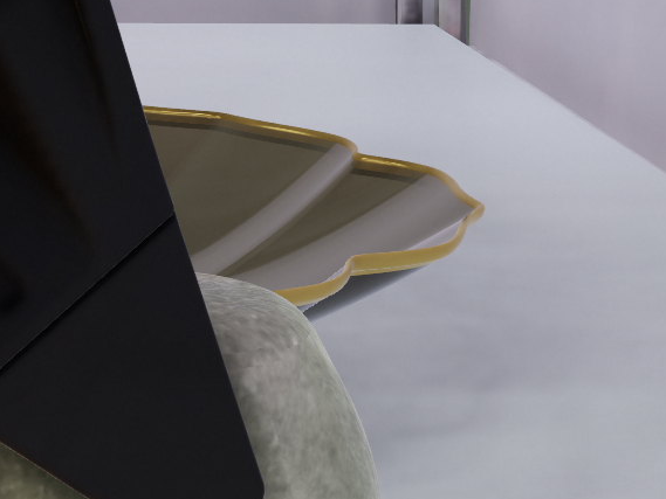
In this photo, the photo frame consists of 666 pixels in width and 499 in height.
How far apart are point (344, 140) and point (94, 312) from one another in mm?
377

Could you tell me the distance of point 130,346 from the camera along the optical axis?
0.234 m

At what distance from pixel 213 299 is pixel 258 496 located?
2.8 cm

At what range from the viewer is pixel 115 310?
0.231 metres

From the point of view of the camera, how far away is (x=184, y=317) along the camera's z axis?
23.5 centimetres

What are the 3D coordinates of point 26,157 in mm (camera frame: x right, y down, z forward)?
(-28, -9, 223)

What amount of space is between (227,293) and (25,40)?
0.204ft

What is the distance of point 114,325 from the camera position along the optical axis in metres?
0.232

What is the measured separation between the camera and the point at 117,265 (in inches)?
9.05

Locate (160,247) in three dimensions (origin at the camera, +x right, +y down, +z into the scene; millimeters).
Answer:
(-16, 0, 231)

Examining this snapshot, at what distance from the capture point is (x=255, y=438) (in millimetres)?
255

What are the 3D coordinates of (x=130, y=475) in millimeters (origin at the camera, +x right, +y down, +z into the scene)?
(-20, 22, 240)

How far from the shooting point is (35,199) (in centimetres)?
22.5

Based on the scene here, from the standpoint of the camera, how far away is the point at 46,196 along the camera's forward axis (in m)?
0.225

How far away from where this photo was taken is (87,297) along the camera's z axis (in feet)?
0.753
